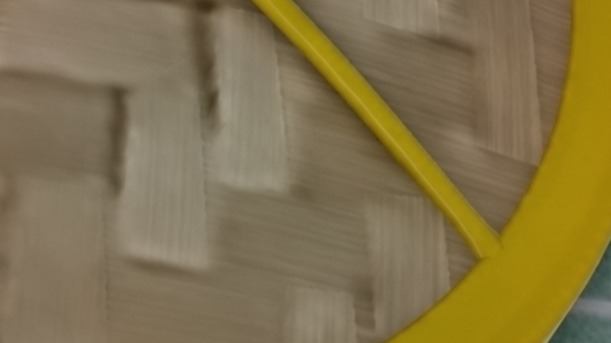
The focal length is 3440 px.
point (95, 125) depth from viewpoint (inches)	18.6
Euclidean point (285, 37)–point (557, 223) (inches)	1.9
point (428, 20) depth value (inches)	20.0
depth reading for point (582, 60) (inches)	20.6
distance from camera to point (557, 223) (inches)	19.8
